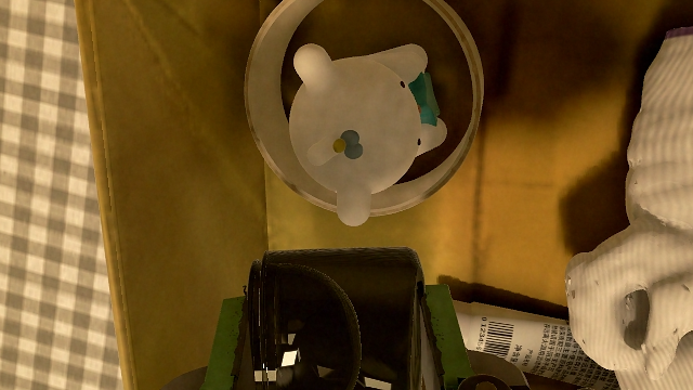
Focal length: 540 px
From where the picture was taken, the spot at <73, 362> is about 32 cm away.
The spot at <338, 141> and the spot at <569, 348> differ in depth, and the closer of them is the spot at <338, 141>.
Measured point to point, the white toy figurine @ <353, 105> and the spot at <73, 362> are 26 cm apart.
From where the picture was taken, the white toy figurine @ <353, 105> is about 16 cm away.
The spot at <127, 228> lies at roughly 15 cm from the camera.
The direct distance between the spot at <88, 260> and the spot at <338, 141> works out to 21 cm.
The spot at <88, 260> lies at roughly 30 cm from the camera.
